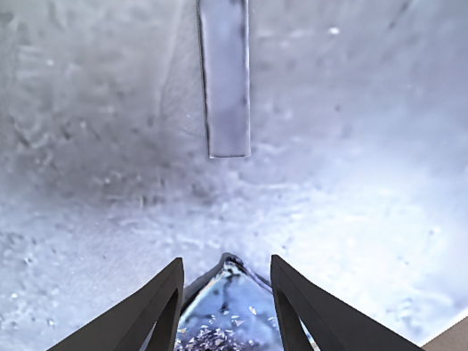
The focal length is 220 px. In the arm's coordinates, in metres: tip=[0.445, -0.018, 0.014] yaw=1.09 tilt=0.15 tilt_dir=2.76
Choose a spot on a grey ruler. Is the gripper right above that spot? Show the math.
Grey ruler: at (232, 2)
Going straight down, the gripper lands at: (227, 229)
Error right in the picture ~ 0.004 m
Error up in the picture ~ 0.134 m
Picture right, in the arm's axes = (cos(yaw), sin(yaw)) = (cos(1.09), sin(1.09)) = (0.462, 0.887)
Picture up, in the arm's axes = (-sin(yaw), cos(yaw)) = (-0.887, 0.462)
Move = error right * picture right + error up * picture up = 0.004 * (0.462, 0.887) + 0.134 * (-0.887, 0.462) = (-0.117, 0.065) m
Goal = tip + move = (0.445, -0.018) + (-0.117, 0.065) = (0.328, 0.047) m
Distance to move = sqrt((-0.117)**2 + 0.065**2) = 0.134 m
Lined up (within 0.02 m)? 0.134 >= 0.02, so no
